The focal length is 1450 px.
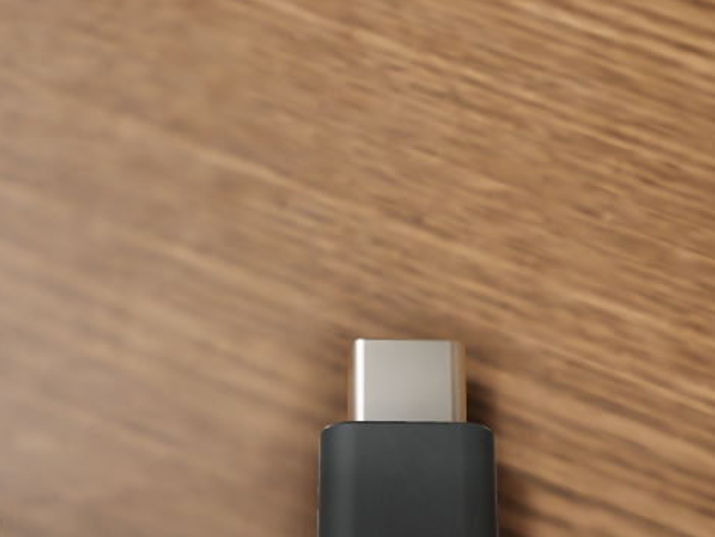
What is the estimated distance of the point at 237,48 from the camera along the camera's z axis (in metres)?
0.118

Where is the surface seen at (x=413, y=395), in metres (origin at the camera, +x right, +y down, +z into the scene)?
(0.004, 0.009, 0.100)

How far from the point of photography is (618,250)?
11.1 centimetres

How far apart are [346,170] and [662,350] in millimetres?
28

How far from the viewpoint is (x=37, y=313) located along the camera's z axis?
0.108 m

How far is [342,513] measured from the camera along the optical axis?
0.311 feet

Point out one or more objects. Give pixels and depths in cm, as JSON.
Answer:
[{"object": "black charging plug", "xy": [412, 516], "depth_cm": 9.5}]

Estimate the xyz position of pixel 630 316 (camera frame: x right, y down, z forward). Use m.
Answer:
(0.020, 0.004, 0.108)

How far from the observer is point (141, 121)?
11.5cm

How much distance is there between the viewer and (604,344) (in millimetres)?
107

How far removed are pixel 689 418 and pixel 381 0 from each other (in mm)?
42

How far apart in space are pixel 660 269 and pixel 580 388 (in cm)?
1.2

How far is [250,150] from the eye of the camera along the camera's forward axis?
0.114m

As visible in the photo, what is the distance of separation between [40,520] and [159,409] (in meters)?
0.011

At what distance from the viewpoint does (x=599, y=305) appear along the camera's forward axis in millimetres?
109
